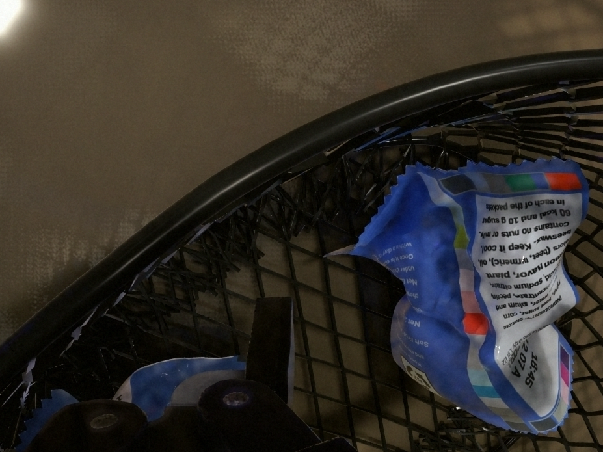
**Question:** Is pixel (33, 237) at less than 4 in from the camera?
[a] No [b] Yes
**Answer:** a

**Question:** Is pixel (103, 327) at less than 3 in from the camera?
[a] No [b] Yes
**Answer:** a

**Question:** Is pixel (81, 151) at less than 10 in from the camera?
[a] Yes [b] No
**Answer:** a

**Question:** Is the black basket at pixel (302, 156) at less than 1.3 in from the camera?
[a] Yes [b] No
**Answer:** b

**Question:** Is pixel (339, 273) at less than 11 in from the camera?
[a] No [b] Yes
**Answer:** b

